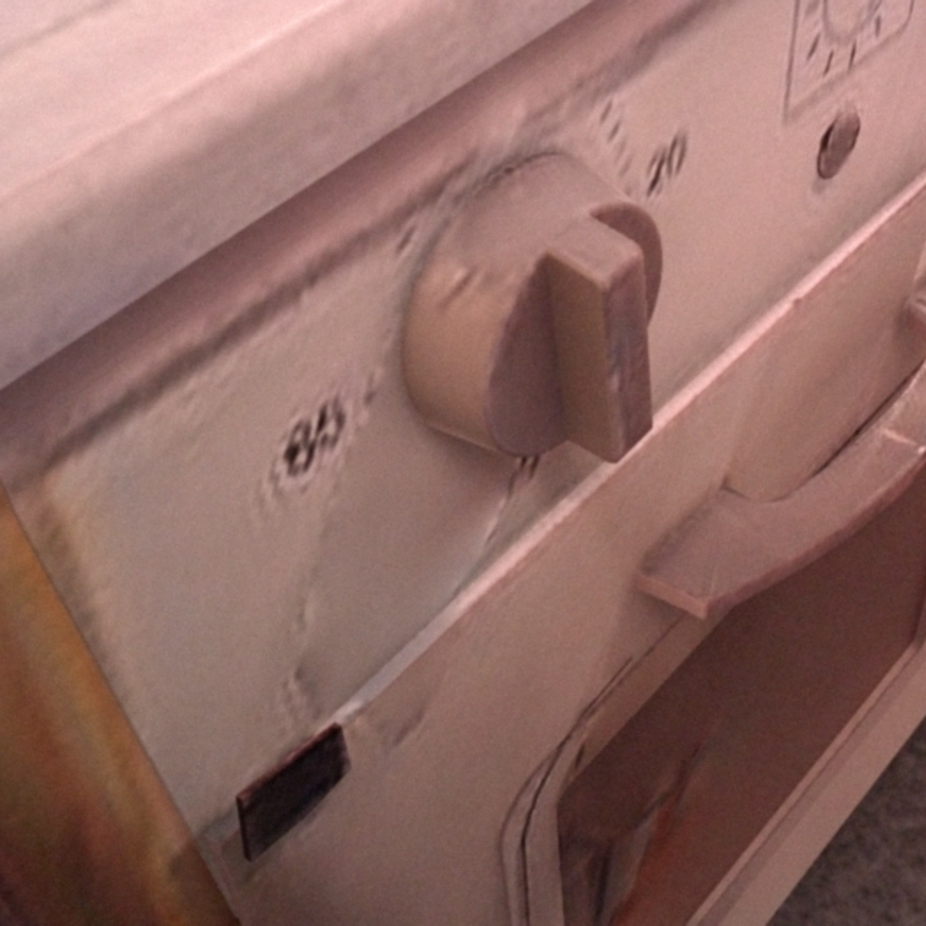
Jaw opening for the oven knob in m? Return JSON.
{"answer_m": 0.031}
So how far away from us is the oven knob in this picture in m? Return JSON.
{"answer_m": 0.194}
